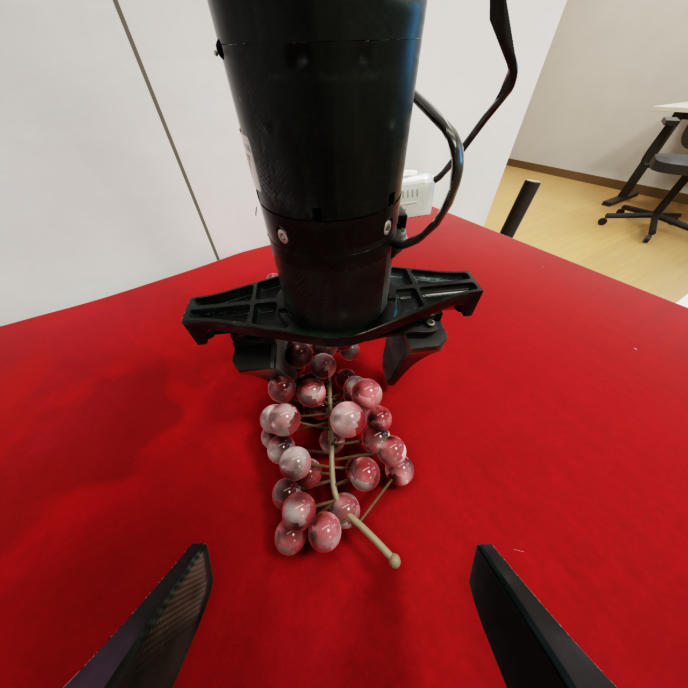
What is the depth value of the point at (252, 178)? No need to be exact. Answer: about 9 cm
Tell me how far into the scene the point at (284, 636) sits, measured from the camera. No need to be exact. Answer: about 12 cm
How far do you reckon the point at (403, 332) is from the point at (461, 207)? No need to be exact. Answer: about 62 cm
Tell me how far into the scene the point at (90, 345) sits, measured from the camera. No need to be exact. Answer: about 26 cm
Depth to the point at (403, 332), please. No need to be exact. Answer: about 15 cm
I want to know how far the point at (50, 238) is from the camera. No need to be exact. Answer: about 29 cm
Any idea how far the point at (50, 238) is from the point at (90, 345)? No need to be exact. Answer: about 14 cm
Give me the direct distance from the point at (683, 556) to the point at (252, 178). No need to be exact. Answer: about 28 cm
